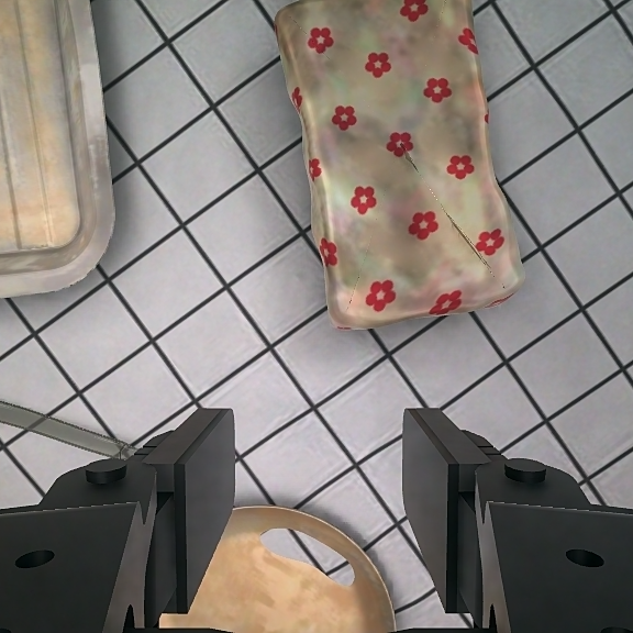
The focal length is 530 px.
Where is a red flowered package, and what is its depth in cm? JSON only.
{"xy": [358, 107], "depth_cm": 22.8}
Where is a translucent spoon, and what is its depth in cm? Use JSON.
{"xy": [77, 433], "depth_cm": 26.5}
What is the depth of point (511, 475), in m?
0.066
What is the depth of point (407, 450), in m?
0.107
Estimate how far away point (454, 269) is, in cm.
23.2
